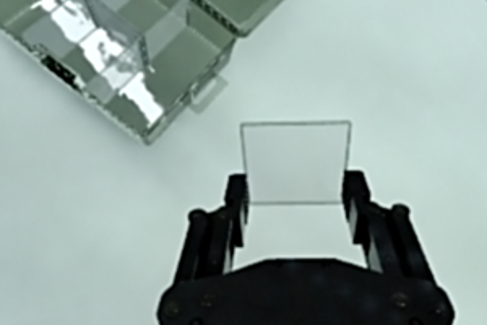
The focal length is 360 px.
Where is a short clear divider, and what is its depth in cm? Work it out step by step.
Pixel: (275, 173)
Edge pixels: (243, 163), (347, 162)
Size in pixels = √((347 - 243)² + (163 - 162)²) = 104 px
Physical size ≈ 4.8 cm
Distance from the camera = focal length · physical size / size in pixels = 360 · 4.8 / 104 = 16.6 cm
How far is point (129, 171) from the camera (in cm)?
28.4
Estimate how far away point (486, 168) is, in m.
0.365
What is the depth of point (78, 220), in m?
0.267
